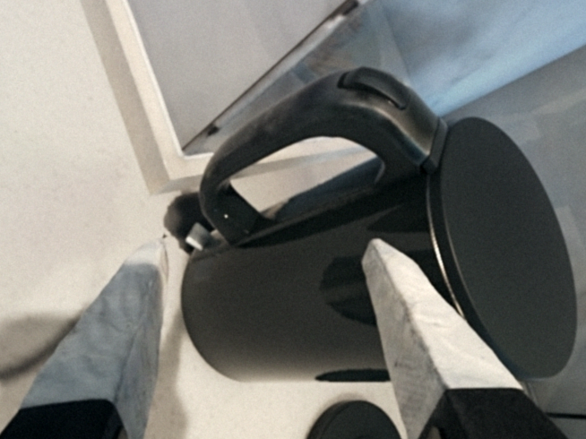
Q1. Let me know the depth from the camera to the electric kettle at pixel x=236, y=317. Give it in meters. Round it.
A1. about 0.27 meters

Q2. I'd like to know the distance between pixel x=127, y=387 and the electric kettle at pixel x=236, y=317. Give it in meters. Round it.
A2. about 0.20 meters

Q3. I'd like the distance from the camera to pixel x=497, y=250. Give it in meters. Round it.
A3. about 0.19 meters

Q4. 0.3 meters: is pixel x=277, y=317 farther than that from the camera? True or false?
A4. false

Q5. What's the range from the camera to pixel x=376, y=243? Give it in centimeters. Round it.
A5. about 12 centimeters

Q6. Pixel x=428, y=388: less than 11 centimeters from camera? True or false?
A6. true

